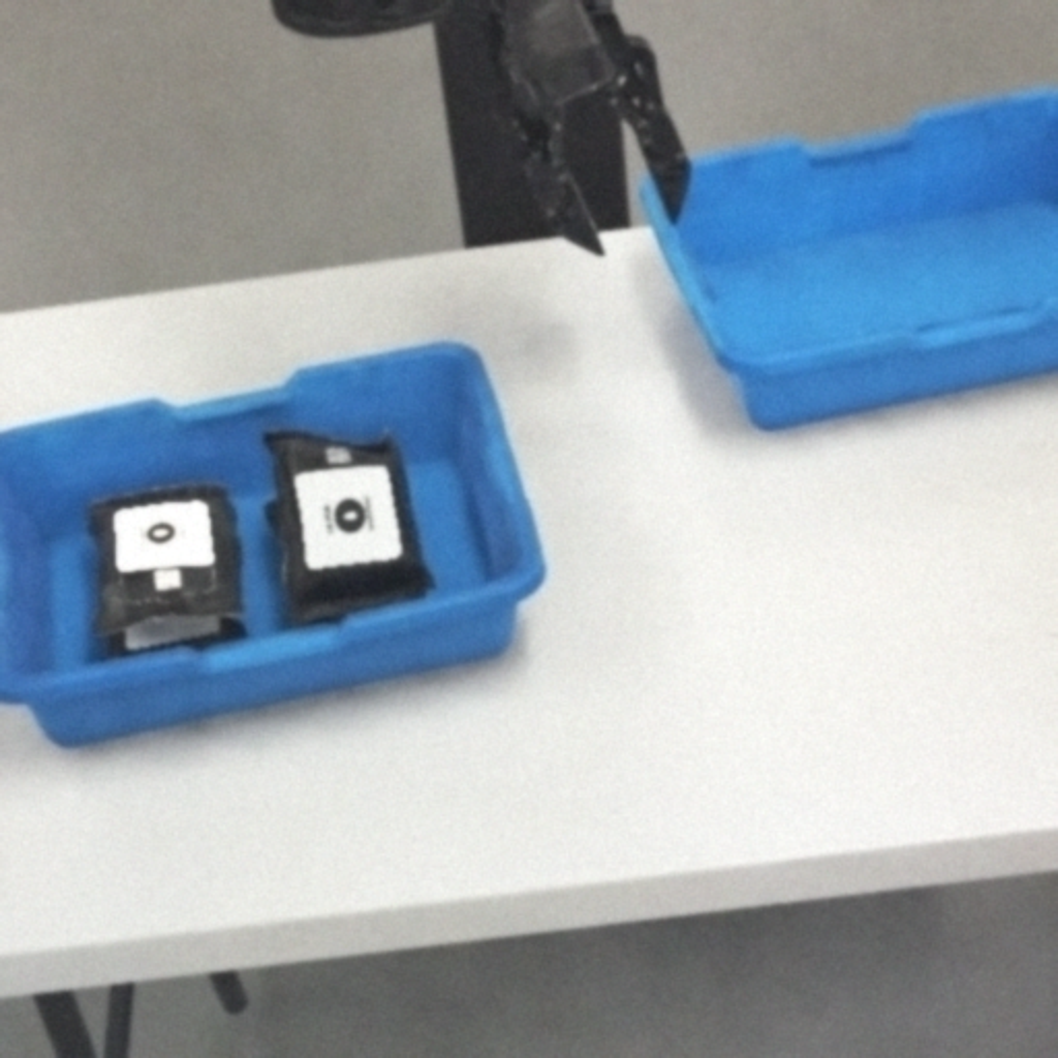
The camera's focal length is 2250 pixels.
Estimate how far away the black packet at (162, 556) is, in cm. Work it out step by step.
Real span ≈ 8.6 cm
Endpoints: (97, 566), (241, 545)
Apparent span = √((241 − 97)² + (566 − 545)²) = 146 px
Distance from the camera = focal length × real span ÷ apparent span = 2250 × 8.6 ÷ 146 = 132.5 cm
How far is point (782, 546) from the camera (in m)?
1.365
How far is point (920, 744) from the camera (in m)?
1.235
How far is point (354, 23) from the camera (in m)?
1.275
